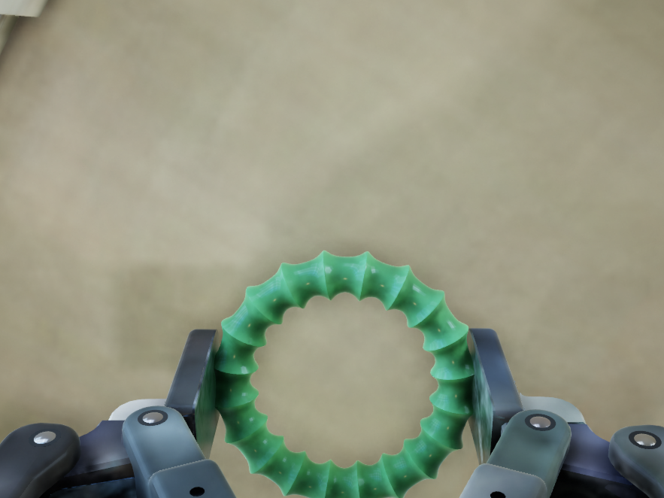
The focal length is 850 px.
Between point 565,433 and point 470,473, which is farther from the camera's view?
point 470,473

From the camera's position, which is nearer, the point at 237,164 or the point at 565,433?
the point at 565,433

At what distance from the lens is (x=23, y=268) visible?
0.766 feet

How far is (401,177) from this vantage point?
0.745 ft

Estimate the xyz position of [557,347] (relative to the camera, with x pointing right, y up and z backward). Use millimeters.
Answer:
(63, -28, -238)

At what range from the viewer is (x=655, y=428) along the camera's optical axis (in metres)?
0.161

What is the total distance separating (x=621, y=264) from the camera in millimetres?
233

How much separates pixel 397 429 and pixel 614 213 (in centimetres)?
8.6

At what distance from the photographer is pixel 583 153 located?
0.740 feet

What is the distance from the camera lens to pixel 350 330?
0.779 feet

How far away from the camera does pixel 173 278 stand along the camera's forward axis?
9.21 inches

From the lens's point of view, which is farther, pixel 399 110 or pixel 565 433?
pixel 399 110

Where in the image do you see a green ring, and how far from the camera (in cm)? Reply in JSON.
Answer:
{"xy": [410, 465], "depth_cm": 20.1}

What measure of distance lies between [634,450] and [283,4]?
13.5 cm

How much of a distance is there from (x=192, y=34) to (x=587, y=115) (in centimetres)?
10.4

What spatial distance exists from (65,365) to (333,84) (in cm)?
10.8

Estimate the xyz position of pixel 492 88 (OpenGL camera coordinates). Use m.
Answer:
(0.042, 0.042, -0.222)

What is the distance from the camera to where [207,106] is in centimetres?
22.3
